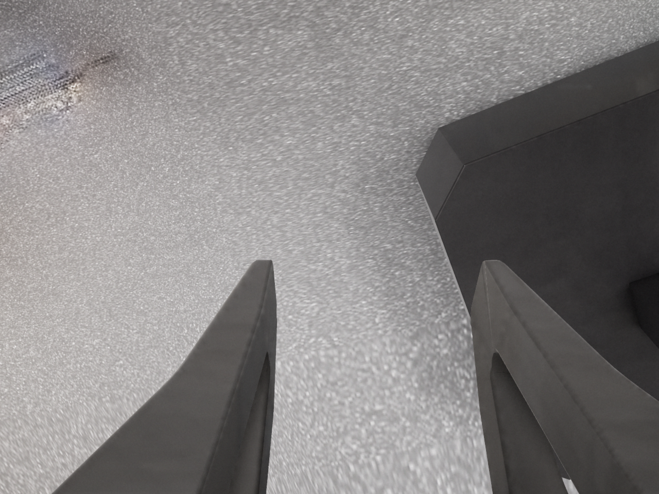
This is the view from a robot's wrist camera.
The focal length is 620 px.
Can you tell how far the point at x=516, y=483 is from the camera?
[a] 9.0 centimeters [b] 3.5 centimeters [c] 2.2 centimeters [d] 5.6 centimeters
a
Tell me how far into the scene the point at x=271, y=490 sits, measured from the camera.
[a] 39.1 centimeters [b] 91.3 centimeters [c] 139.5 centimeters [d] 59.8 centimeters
c
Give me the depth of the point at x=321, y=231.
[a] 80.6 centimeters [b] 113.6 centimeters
b
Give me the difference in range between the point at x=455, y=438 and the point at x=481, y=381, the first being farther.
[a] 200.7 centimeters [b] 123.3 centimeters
b
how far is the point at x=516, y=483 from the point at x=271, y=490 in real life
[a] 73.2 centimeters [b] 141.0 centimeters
b
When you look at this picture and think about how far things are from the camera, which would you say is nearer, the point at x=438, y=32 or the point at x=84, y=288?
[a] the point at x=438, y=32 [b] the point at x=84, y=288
a
